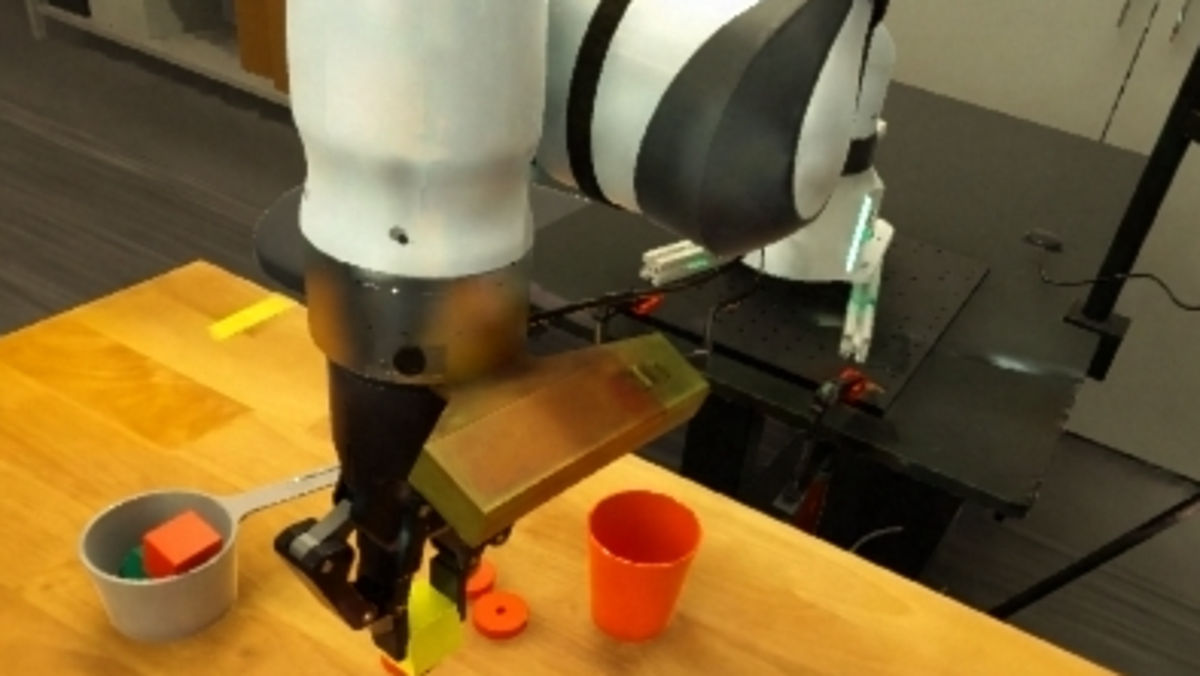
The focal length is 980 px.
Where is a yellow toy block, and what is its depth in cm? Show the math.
Position in the image: (437, 628)
Edges: (419, 675), (443, 594)
Size in pixels = sqrt((443 - 419)^2 + (675 - 594)^2) = 84 px
Physical size ≈ 4.3 cm
Distance = focal length * physical size / size in pixels = 980 * 4.3 / 84 = 50.2 cm
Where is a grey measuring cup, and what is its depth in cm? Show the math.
Position in the image: (162, 613)
Edges: (207, 493), (225, 614)
Size in pixels = sqrt((225 - 207)^2 + (614 - 493)^2) = 122 px
Physical size ≈ 8.0 cm
Distance = focal length * physical size / size in pixels = 980 * 8.0 / 122 = 64.3 cm
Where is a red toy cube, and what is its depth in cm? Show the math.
Position in the image: (181, 534)
Edges: (143, 564), (212, 530)
Size in pixels = sqrt((212 - 143)^2 + (564 - 530)^2) = 77 px
Physical size ≈ 4.4 cm
Distance = focal length * physical size / size in pixels = 980 * 4.4 / 77 = 56.0 cm
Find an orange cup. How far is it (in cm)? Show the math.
Position in the image: (656, 537)
Edges: (645, 490), (645, 641)
Size in pixels = 641 - 490 = 151 px
Physical size ≈ 10.4 cm
Distance = focal length * physical size / size in pixels = 980 * 10.4 / 151 = 67.5 cm
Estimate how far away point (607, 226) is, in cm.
113.8
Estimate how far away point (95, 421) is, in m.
0.765
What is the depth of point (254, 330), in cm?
90.1
